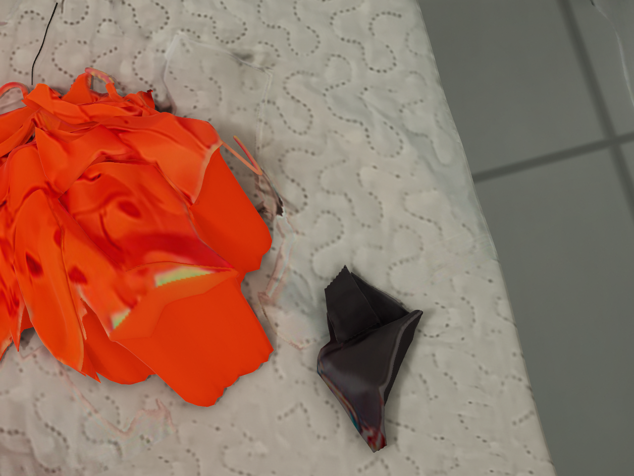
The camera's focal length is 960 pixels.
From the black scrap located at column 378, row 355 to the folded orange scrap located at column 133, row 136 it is 7.0 inches.
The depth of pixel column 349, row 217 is 22.4 inches.
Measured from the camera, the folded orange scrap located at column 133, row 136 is 20.0 inches away.
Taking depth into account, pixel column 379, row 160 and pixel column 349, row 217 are 1.6 inches apart.
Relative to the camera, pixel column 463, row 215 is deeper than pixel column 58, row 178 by 3.3 inches.
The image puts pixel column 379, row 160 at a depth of 22.7 inches.
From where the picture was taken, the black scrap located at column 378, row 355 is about 20.9 inches away.
